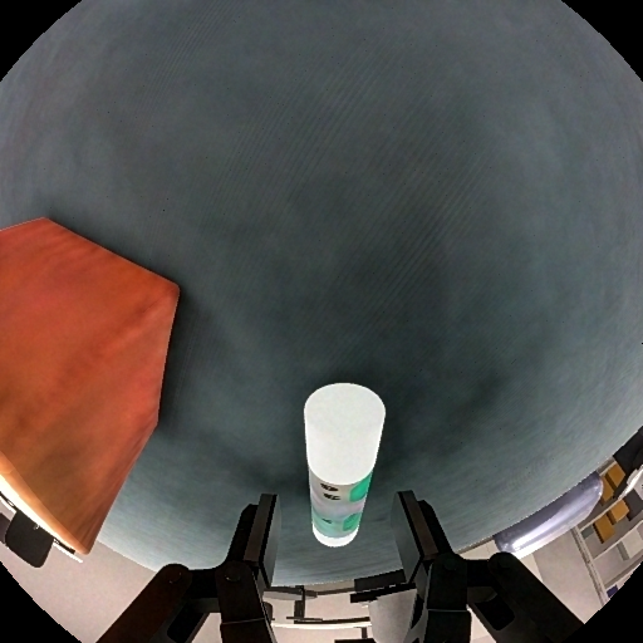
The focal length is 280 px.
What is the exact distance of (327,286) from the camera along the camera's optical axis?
7.4cm

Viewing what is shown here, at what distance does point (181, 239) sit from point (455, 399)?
0.348 ft

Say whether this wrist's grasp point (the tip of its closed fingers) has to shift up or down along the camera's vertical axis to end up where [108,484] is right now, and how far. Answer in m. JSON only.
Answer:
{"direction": "up", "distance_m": 0.034}

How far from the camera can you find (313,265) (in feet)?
0.23

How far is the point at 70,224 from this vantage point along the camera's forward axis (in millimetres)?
63

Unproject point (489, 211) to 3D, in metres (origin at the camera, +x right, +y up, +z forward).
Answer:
(0.047, 0.031, 0.064)

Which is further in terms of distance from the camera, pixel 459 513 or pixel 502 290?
pixel 459 513

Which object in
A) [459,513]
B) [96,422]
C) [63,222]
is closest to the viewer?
[96,422]

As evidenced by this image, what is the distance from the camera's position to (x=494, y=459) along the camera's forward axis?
0.369 ft

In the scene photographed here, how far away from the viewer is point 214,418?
0.10 m

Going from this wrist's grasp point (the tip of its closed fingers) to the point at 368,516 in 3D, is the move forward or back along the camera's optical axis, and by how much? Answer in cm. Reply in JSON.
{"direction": "forward", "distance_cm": 3.6}

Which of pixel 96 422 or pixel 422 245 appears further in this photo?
pixel 422 245

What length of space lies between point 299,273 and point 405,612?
0.47 meters

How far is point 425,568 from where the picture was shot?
2.36 inches

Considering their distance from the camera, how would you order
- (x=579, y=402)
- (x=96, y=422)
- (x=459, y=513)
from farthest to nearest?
(x=459, y=513), (x=579, y=402), (x=96, y=422)

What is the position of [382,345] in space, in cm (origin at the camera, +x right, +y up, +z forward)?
(1.8, -0.7, 8.2)

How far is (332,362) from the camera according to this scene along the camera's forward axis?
8.4 centimetres

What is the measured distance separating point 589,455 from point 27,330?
0.31 m

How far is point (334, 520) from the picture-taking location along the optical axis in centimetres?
9.0

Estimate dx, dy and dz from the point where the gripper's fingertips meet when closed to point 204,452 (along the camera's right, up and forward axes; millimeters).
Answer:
(-59, 23, 10)

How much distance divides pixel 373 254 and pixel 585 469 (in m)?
0.28

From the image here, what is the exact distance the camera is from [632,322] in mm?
78

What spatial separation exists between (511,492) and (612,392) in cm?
9.7

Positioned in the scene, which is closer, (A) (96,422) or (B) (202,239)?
(A) (96,422)

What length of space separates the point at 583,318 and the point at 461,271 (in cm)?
6.9

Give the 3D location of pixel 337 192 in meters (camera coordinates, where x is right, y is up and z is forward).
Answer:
(0.004, 0.032, 0.063)

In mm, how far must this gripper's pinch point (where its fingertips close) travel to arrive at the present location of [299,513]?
46
